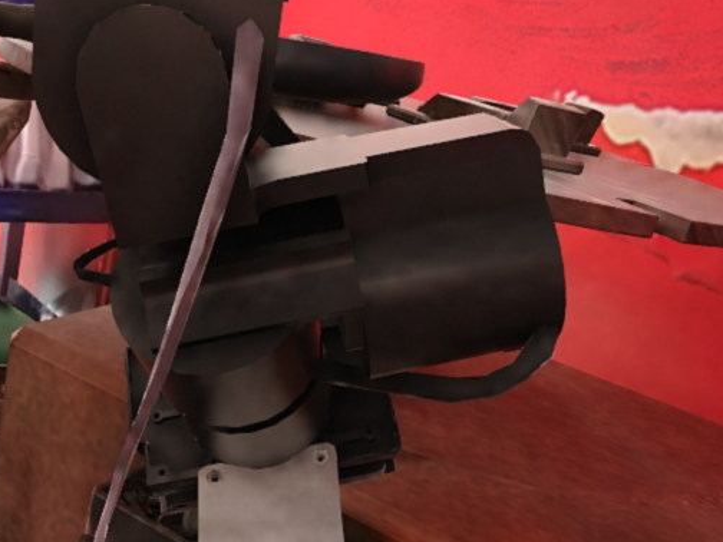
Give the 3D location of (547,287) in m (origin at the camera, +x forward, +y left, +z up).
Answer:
(0.236, -0.052, -0.005)

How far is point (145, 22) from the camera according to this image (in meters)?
0.190

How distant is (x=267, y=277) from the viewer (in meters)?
0.228

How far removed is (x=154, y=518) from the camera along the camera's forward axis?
0.452 m

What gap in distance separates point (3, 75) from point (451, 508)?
1.179ft

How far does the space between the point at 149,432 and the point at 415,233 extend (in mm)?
151

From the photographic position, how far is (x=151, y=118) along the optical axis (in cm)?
19.6

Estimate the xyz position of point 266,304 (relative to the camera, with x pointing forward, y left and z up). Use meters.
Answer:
(0.226, 0.026, -0.009)

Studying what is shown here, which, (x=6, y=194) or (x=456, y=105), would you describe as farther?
(x=6, y=194)

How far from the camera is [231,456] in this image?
300mm

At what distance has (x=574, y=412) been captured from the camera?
69.0 cm

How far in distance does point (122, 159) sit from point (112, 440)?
39.0 cm

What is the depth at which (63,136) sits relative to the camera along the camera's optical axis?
20.1cm

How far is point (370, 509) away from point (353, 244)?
0.281m

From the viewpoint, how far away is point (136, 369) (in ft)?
1.101

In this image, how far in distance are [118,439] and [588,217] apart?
0.338 m

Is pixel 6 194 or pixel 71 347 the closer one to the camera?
pixel 71 347

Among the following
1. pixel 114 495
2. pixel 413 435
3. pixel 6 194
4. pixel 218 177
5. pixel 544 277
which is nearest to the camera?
pixel 218 177

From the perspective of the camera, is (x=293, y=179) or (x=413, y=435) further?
(x=413, y=435)

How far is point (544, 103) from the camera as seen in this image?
46.6 centimetres

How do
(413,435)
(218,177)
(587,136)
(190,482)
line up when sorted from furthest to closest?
1. (587,136)
2. (413,435)
3. (190,482)
4. (218,177)

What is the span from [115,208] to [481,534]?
0.340 meters

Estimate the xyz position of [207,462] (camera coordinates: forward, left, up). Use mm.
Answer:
(314, 58, -72)
